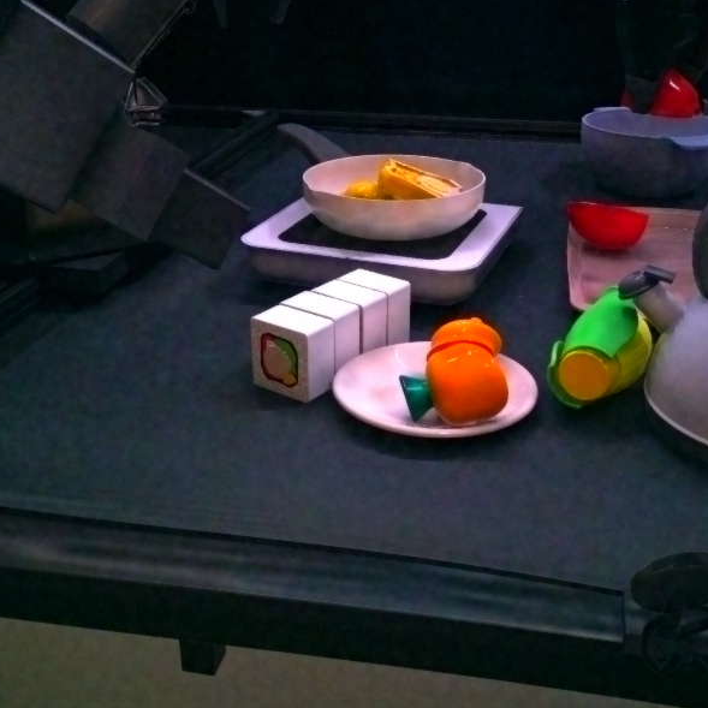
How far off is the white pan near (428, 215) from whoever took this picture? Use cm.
57.7
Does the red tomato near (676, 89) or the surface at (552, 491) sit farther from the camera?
red tomato near (676, 89)
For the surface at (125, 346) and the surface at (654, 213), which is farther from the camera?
surface at (654, 213)
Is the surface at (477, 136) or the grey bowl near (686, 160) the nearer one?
grey bowl near (686, 160)
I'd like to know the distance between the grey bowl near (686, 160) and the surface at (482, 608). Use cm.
54.3
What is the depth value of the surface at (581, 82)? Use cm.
98.6
